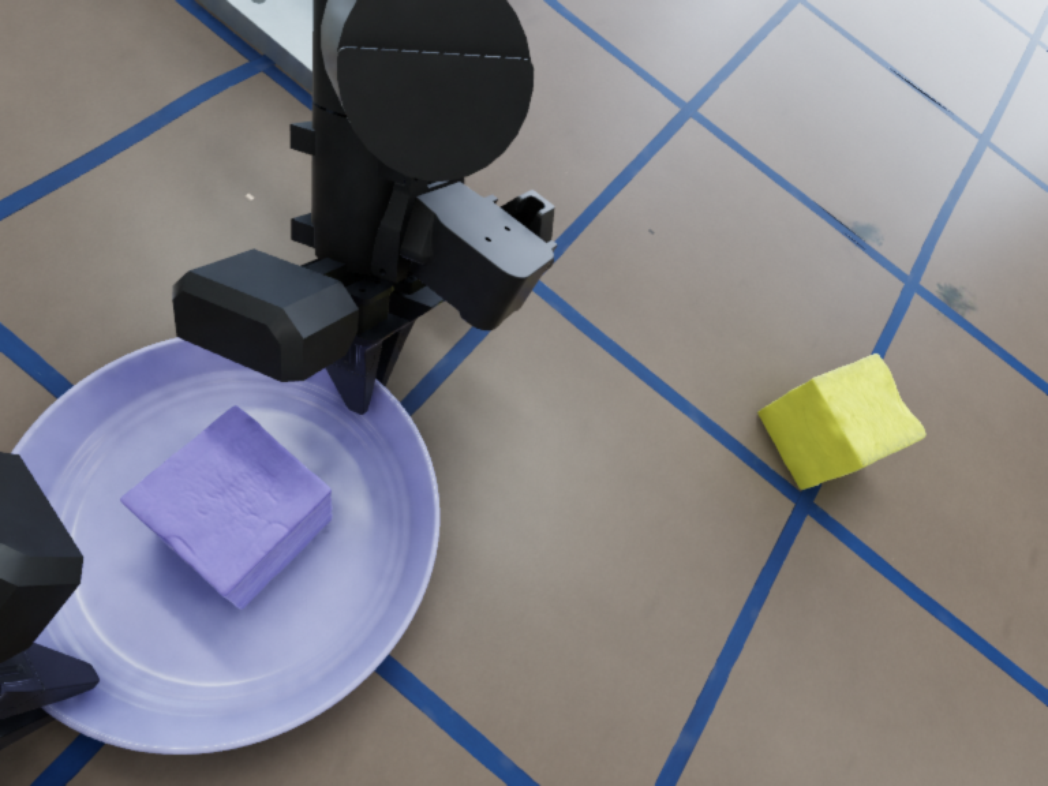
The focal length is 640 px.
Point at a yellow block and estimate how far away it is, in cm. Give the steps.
Location: (824, 425)
Endpoints: (818, 376), (864, 467)
Span in the image = sqrt((864 - 818)**2 + (467 - 376)**2) = 102 px
True span ~ 6.0 cm
Distance from the camera = focal length * true span / span in the image = 640 * 6.0 / 102 = 37.6 cm
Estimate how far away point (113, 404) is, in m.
0.324
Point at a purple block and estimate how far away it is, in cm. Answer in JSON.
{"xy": [234, 489], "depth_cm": 27.5}
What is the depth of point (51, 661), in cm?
25.8
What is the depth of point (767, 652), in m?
0.380
